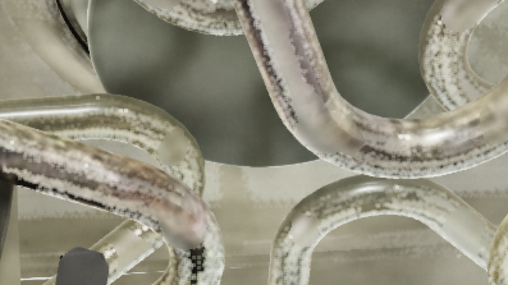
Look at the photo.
Q1. Operator question: is the surface at column 404, row 257 on the right of the gripper?
A) No
B) Yes
A1. B

Q2. Quick check: fingertips to the surface at column 404, row 257, along the approach axis, how far?
A) 4.6 centimeters
B) 9.3 centimeters
A2. B

Q3. From what the wrist cam shows, up or down to be dead-on the surface at column 404, row 257?
A) up
B) down
A3. B

